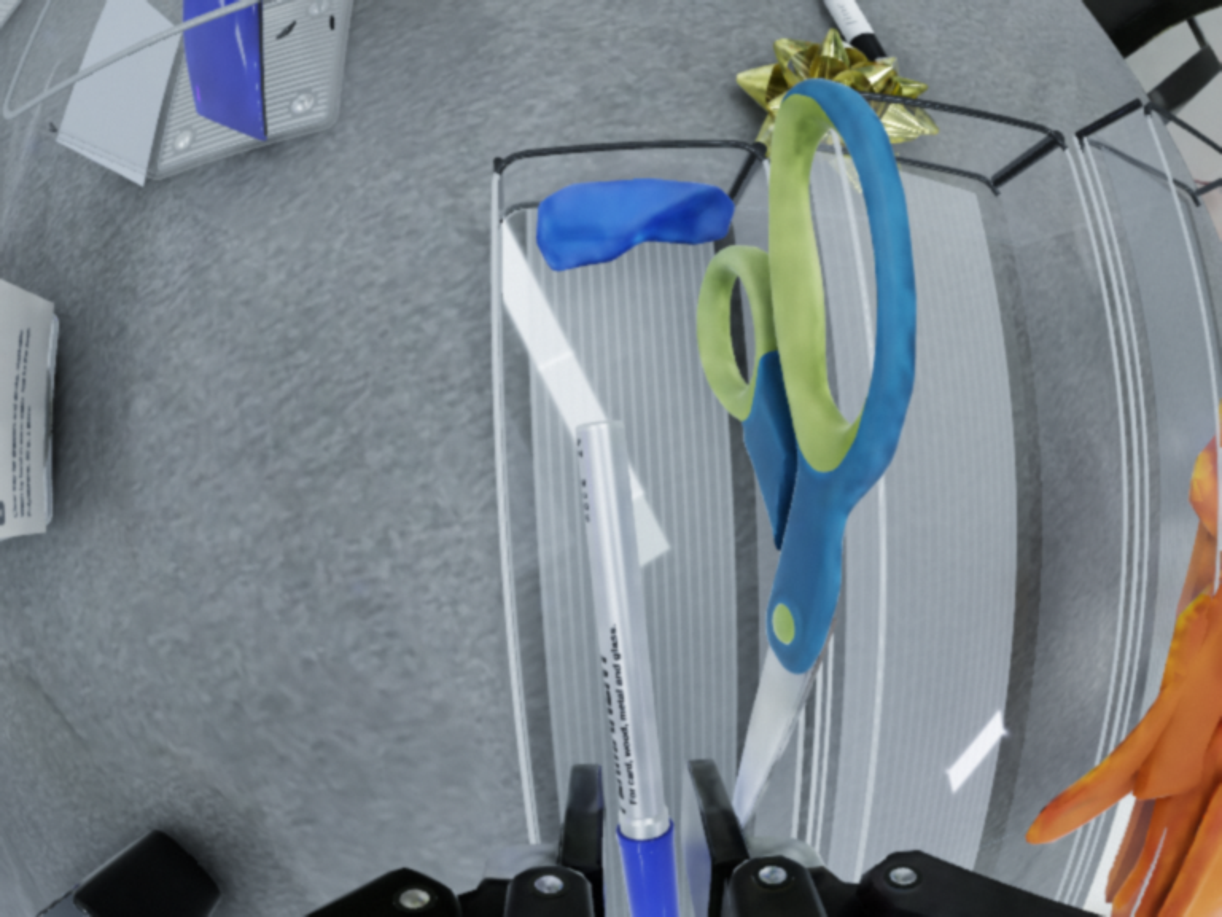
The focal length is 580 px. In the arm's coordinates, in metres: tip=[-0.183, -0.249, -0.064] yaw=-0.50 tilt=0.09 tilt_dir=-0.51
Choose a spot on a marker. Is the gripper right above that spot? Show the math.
Marker: pixel (630, 690)
Where the gripper would land: (627, 740)
Offset right in the picture ≈ 0.001 m
Offset up in the picture ≈ 0.015 m
Picture right, in the arm's axes = (cos(yaw), sin(yaw)) = (cos(-0.50), sin(-0.50)) = (0.878, -0.479)
Picture up, in the arm's axes = (-sin(yaw), cos(yaw)) = (0.479, 0.878)
Move = offset right × picture right + offset up × picture up = 0.001 × (0.878, -0.479) + 0.015 × (0.479, 0.878) = (0.008, 0.013) m
New position = tip + move = (-0.183, -0.249) + (0.008, 0.013) = (-0.175, -0.236) m
Length of the move = √(0.008² + 0.013²) = 0.015 m
Lined up (within 0.02 m)? 0.015 < 0.02, so yes
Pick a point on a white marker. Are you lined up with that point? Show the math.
White marker: pixel (853, 18)
Where the gripper would land: (627, 740)
Offset right in the picture ≈ 0.092 m
Offset up in the picture ≈ 0.249 m
Picture right, in the arm's axes = (cos(yaw), sin(yaw)) = (cos(-0.50), sin(-0.50)) = (0.878, -0.479)
Picture up, in the arm's axes = (-sin(yaw), cos(yaw)) = (0.479, 0.878)
Move = offset right × picture right + offset up × picture up = 0.092 × (0.878, -0.479) + 0.249 × (0.479, 0.878) = (0.200, 0.175) m
New position = tip + move = (-0.183, -0.249) + (0.200, 0.175) = (0.017, -0.074) m
Length of the move = √(0.200² + 0.175²) = 0.266 m
Lined up (within 0.02 m)? 0.266 ≥ 0.02, so no
